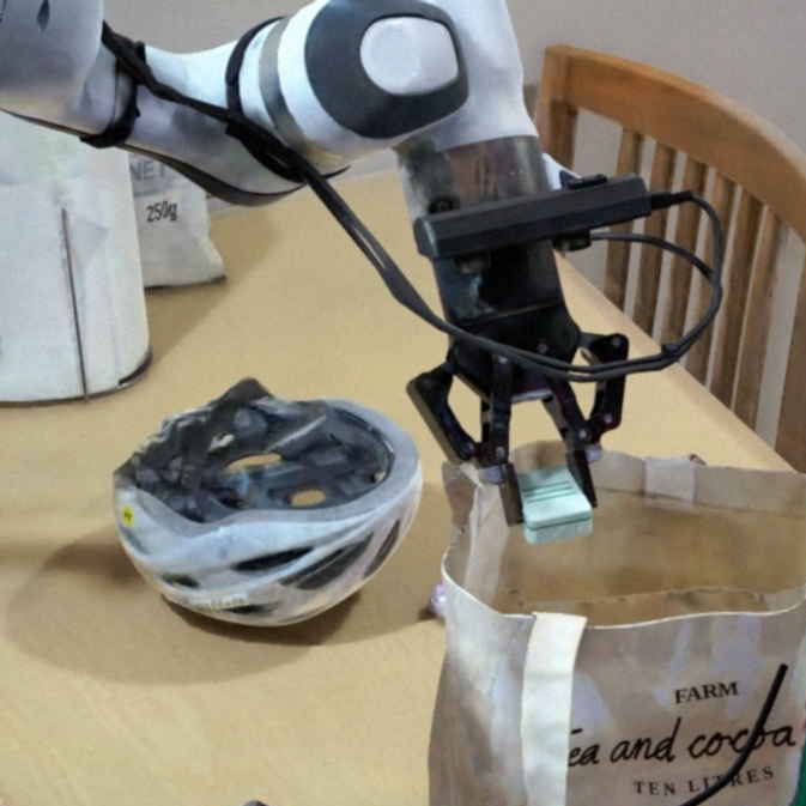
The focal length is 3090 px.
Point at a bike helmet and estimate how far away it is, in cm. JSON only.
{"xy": [249, 558], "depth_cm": 233.6}
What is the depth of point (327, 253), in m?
2.970
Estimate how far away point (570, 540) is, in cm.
205.3
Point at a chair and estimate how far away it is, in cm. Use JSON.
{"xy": [803, 199], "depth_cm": 284.0}
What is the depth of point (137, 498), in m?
2.373
